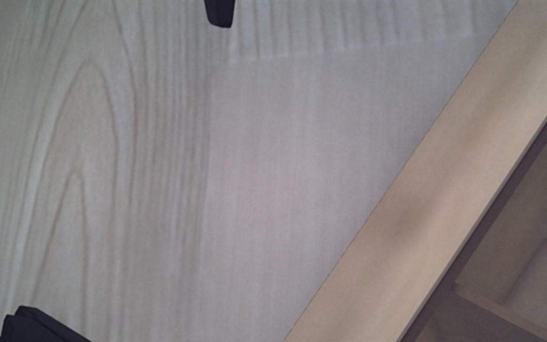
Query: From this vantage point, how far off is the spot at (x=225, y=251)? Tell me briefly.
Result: Around 58.7 cm.
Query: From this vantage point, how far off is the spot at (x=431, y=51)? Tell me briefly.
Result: Around 60.5 cm.
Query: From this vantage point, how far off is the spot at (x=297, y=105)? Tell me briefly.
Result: Around 60.6 cm.
